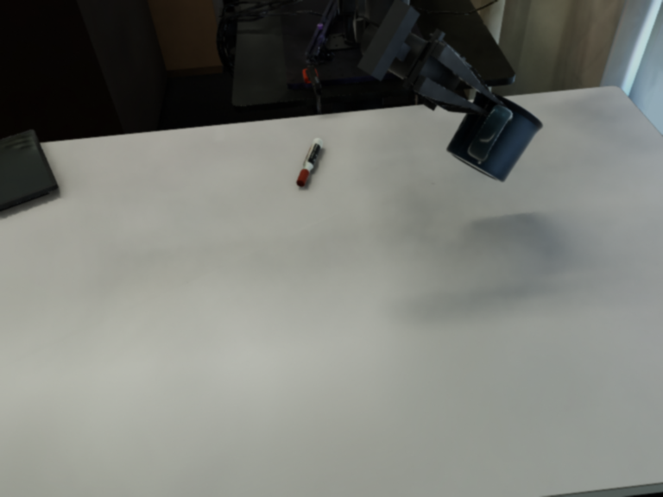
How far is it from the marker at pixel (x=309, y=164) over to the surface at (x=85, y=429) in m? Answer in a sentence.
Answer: In the real scene, the marker at pixel (x=309, y=164) and the surface at (x=85, y=429) are separated by 0.534 meters, point to point.
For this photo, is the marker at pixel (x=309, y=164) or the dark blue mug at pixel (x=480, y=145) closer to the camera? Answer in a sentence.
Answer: Of the marker at pixel (x=309, y=164) and the dark blue mug at pixel (x=480, y=145), the camera is closer to the dark blue mug.
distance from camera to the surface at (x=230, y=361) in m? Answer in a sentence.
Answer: Relative to the camera, the surface at (x=230, y=361) sits at a depth of 0.740 meters.
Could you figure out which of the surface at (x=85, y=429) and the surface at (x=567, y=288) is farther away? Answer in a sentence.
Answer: Comparing the surface at (x=85, y=429) with the surface at (x=567, y=288), the object at greater depth is the surface at (x=567, y=288).
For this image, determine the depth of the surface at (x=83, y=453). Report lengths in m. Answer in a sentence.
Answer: Measured from the camera, the surface at (x=83, y=453) is 0.663 meters away.
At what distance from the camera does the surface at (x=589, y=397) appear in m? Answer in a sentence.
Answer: Along the camera's viewing axis, the surface at (x=589, y=397) is 0.679 meters out.
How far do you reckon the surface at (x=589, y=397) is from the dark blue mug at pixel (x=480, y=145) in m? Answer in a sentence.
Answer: Measured point to point, the surface at (x=589, y=397) and the dark blue mug at pixel (x=480, y=145) are 0.332 meters apart.
